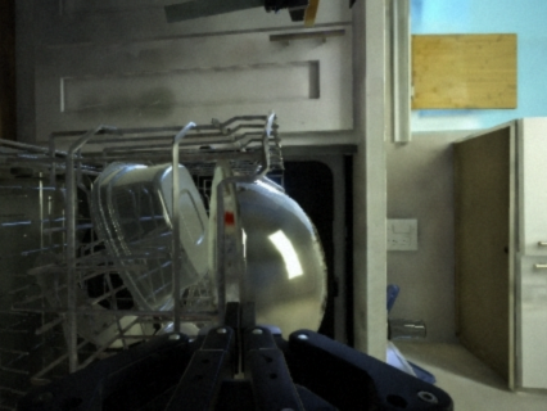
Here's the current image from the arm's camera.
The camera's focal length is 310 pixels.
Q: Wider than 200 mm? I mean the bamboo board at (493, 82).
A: yes
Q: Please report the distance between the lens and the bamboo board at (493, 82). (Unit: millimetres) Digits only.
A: 1230
